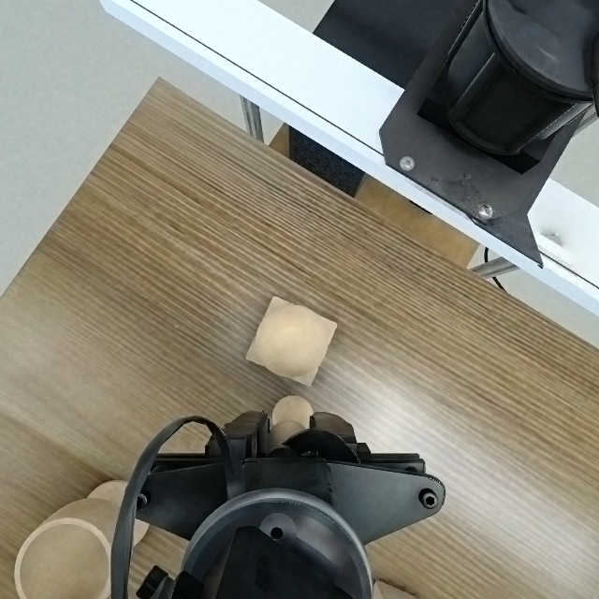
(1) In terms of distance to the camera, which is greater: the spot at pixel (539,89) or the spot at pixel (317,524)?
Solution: the spot at pixel (539,89)
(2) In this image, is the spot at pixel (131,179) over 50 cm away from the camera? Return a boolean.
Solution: false
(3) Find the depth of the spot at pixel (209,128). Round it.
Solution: 27 cm
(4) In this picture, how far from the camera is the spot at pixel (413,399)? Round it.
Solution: 25 cm
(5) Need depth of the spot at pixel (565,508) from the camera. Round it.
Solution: 25 cm
